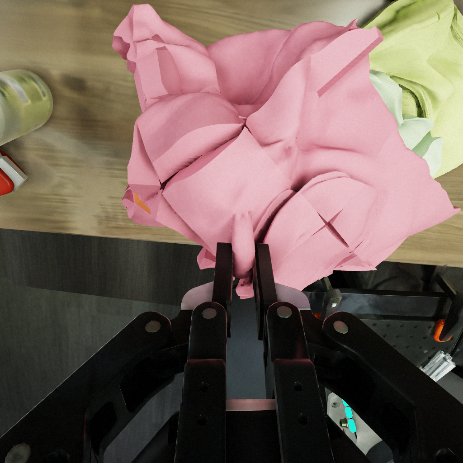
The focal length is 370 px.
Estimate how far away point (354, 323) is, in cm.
12.2
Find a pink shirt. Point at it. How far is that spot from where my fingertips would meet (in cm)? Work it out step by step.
Where the fingertips would meet: pixel (242, 261), depth ≈ 17.0 cm
Pink shirt: pixel (330, 162), depth ≈ 17.2 cm
Forward = object depth − fingertip depth = 17.2 − 17.0 = 0.2 cm
Right of the fingertips ≈ 4.2 cm
Down from the fingertips ≈ -4.6 cm
Distance = √(forward² + right² + down²) = √(0.2² + 4.2² + (-4.6)²) = 6.2 cm
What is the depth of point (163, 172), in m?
0.176
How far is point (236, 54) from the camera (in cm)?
22.3
